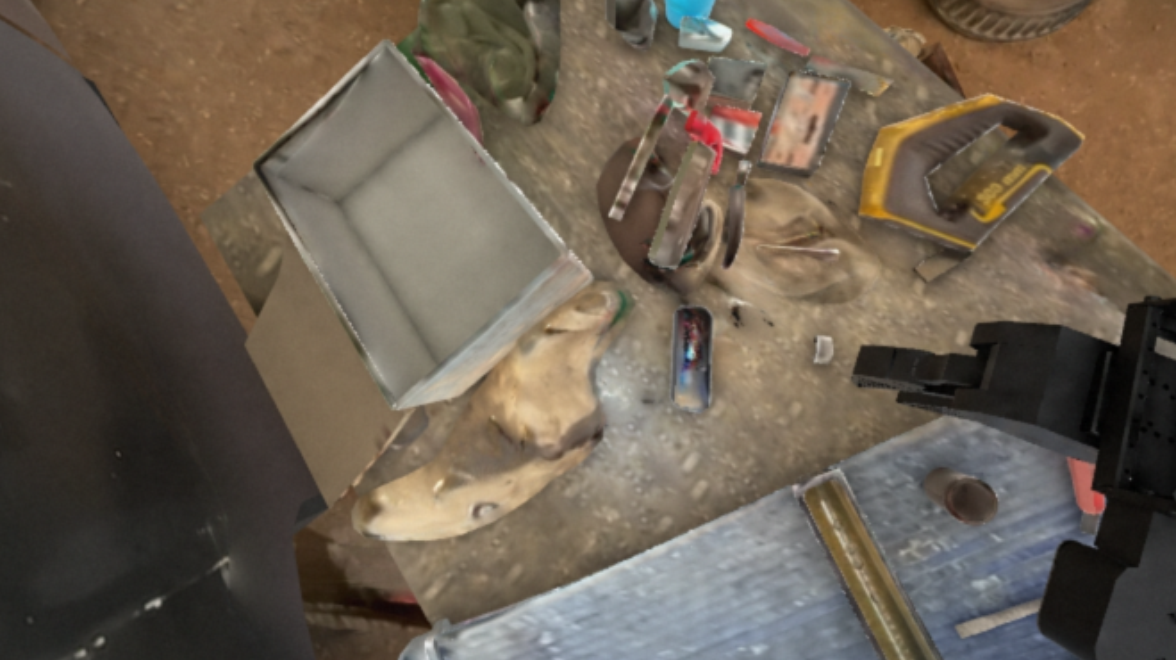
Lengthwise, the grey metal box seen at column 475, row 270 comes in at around 0.324 m.
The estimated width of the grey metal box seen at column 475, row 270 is 0.204 m.
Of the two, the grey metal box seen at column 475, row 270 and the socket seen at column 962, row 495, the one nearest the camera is the socket.
